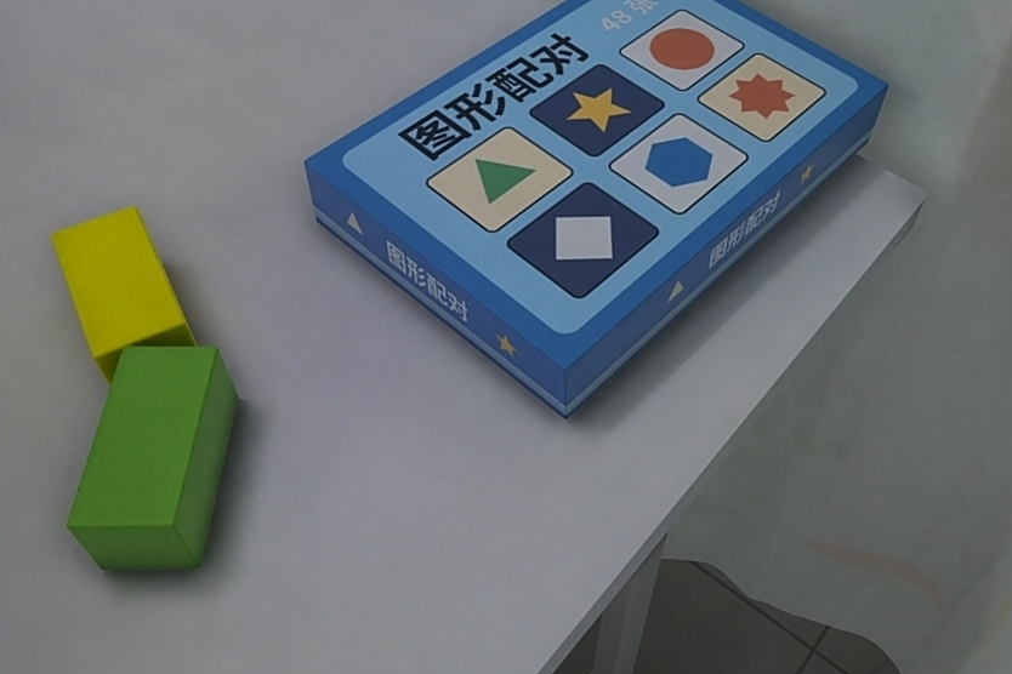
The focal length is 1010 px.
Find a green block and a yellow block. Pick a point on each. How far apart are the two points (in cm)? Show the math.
Green block: pixel (166, 444), depth ≈ 29.2 cm
Yellow block: pixel (112, 280), depth ≈ 32.9 cm
Offset across the image ≈ 5.8 cm
Depth offset = 32.9 - 29.2 = 3.7 cm
Distance = √(offset across the image² + depth offset²) = √(5.8² + 3.7²) = 6.9 cm
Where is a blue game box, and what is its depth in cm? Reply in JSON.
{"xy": [482, 198], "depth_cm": 35.7}
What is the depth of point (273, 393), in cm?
33.9
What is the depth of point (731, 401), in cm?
34.9
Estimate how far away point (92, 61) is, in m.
0.438
